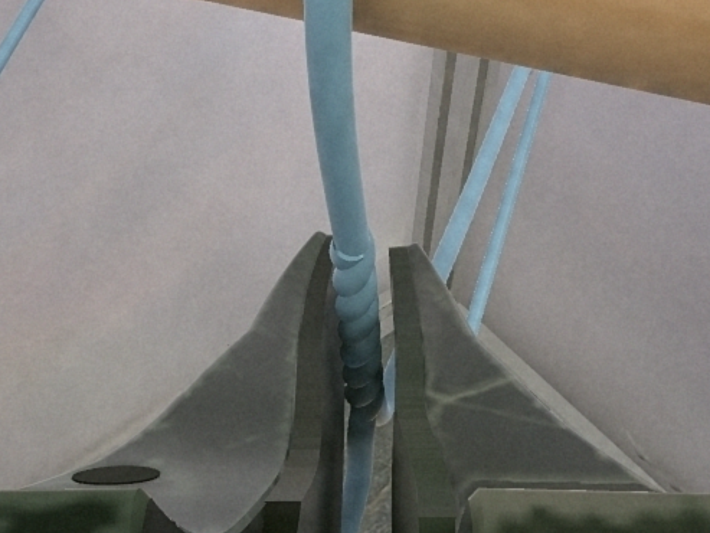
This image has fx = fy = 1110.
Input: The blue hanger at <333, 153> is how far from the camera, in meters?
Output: around 0.095 m
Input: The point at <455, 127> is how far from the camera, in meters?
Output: around 0.683 m
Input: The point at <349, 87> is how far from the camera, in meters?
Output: around 0.089 m
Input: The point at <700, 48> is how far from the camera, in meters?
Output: around 0.082 m
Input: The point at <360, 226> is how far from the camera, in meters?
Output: around 0.108 m
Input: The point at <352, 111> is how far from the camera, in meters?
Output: around 0.092 m
